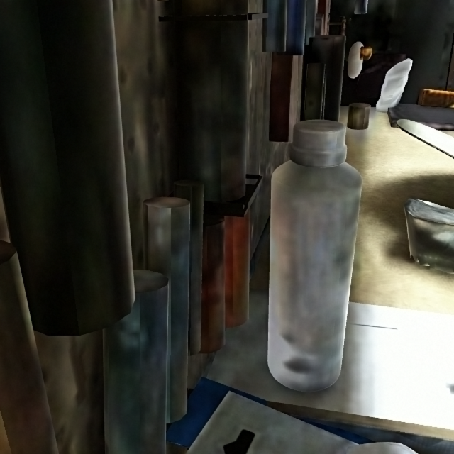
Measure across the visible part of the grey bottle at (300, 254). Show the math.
Real size: about 4.9 cm
Opposite edges: (269, 254), (353, 256)
Size in the image = sqrt((353 - 269)^2 + (256 - 254)^2) = 84 px
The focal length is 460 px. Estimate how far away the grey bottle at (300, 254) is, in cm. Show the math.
Depth = focal length * real size / size in the image = 460 * 4.9 / 84 = 26.8 cm
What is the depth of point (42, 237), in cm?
9.1
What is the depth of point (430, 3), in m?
1.011
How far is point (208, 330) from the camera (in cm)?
23.8
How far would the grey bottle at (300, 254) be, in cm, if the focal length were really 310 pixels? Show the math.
Depth = focal length * real size / size in the image = 310 * 4.9 / 84 = 18.1 cm
